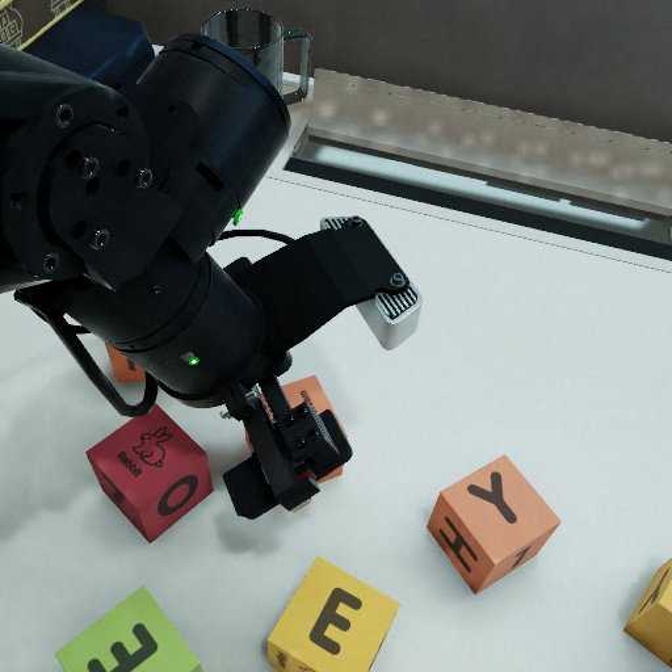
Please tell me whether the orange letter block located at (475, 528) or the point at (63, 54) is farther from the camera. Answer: The point at (63, 54)
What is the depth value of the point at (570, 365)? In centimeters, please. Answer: About 51.9 cm
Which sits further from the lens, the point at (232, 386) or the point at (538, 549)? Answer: The point at (538, 549)
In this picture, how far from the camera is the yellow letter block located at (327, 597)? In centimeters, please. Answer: About 35.1 cm
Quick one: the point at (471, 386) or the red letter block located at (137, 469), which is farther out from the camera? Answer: The point at (471, 386)
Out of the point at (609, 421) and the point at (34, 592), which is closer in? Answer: The point at (34, 592)
